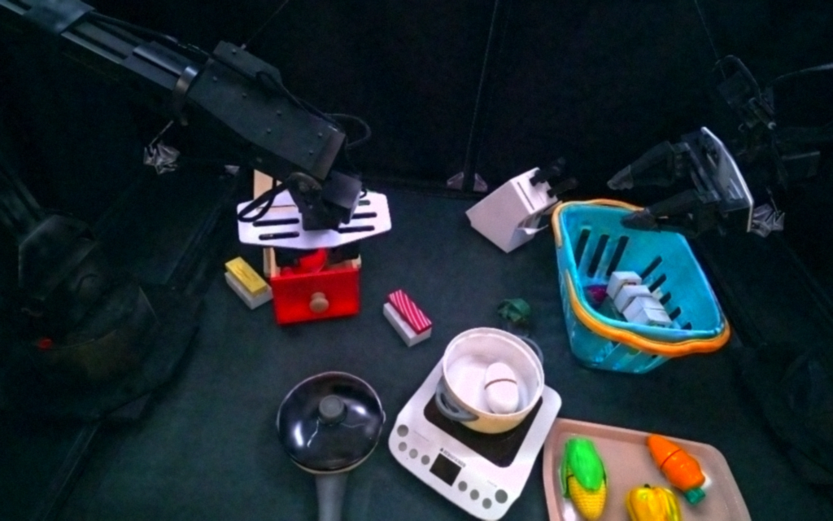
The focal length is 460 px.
camera depth of the toy egg at column 508, row 393 = 52.5 cm
estimated width of the toy pan at column 320, row 428 = 11.8 cm
the blue basket at column 705, row 333 distance from viewpoint = 53.9 cm
